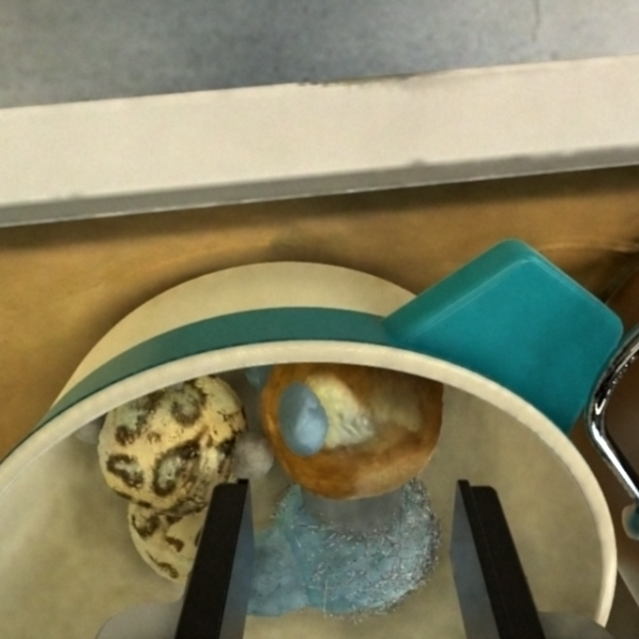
Question: How far is pixel (140, 298) from pixel (53, 30)?
(A) 53.6 cm
(B) 34.4 cm
(C) 83.4 cm
Answer: A

Question: Calculate the distance from the blue-orange plush toy located at (360, 559) to pixel (631, 568).
(A) 3.0 cm
(B) 1.5 cm
(C) 5.8 cm
(D) 11.2 cm
Answer: C

Question: Which is the more faraway one, the blue-orange plush toy located at (360, 559) or pixel (313, 336)?
(A) pixel (313, 336)
(B) the blue-orange plush toy located at (360, 559)
Answer: B

Question: Which is nearer to the camera, would you say: pixel (501, 580) or pixel (631, 568)?
(A) pixel (631, 568)
(B) pixel (501, 580)
Answer: B

Question: Pixel (207, 622) is how far from the camera?
(A) 15.1 cm
(B) 9.9 cm
Answer: B

Question: Distance of pixel (313, 336) relative to pixel (207, 622)?
(A) 4.6 cm
(B) 2.9 cm
(C) 7.3 cm
Answer: A

Question: Where along the depth axis is pixel (53, 30), counting from the camera?
(A) 36.3 cm
(B) 14.3 cm
(C) 57.9 cm
(D) 22.8 cm
Answer: C

Question: Out of pixel (338, 58) and pixel (140, 298), which is closer in?
(A) pixel (338, 58)
(B) pixel (140, 298)
Answer: B

